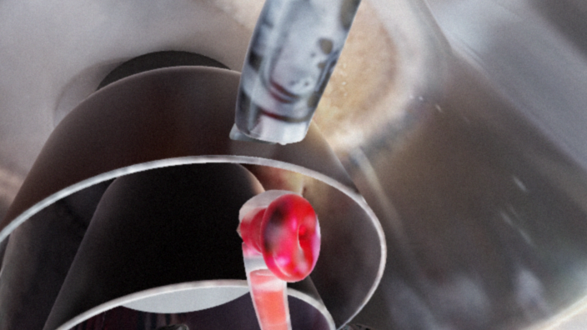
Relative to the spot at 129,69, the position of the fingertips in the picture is lower.
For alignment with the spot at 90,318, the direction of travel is left.
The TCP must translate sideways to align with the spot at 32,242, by 13 cm to the left.
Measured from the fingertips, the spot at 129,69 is 18 cm away.
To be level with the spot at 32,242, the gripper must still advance 9 cm.
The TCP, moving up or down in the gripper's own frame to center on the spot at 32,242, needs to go 4 cm down.
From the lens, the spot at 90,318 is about 24 cm away.
